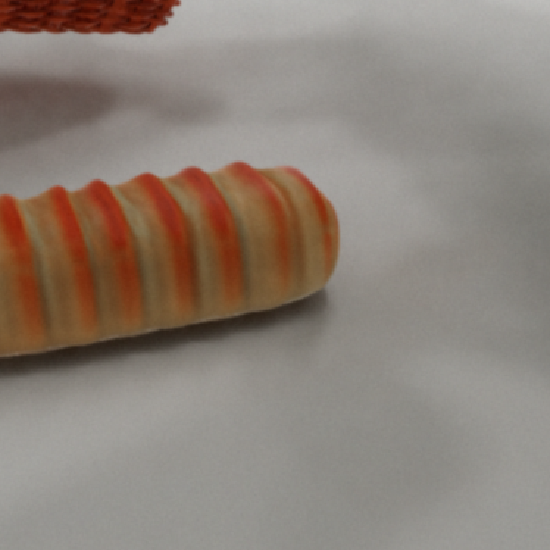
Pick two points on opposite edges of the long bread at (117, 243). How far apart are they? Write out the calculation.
Actual size: about 5.1 cm
Edge pixels: (108, 185), (132, 336)
Size in pixels = sqrt((132 - 108)^2 + (336 - 185)^2) = 153 px
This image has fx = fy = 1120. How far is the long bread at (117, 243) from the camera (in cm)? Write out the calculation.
Depth = focal length * actual size / size in pixels = 1120 * 5.1 / 153 = 37.3 cm
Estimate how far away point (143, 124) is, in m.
0.57
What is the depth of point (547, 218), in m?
0.45
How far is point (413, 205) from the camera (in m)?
0.47
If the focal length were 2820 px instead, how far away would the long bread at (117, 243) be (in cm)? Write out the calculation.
Depth = focal length * actual size / size in pixels = 2820 * 5.1 / 153 = 94.0 cm
